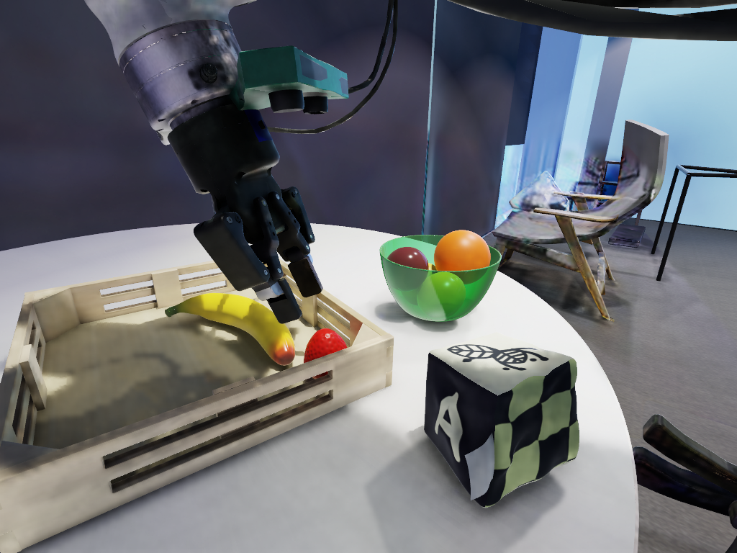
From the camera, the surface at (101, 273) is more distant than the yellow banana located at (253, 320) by 21.2 centimeters.
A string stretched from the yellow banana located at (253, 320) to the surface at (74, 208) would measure 80.5 centimeters.
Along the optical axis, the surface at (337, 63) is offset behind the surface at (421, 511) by 129.0 centimeters.
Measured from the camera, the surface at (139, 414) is 32.1 centimeters away.
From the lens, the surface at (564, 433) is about 26.0 centimeters away.
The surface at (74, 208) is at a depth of 92.8 centimeters.
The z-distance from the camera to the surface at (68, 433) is 30.0 centimeters.
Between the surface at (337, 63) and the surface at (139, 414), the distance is 155.6 centimeters.
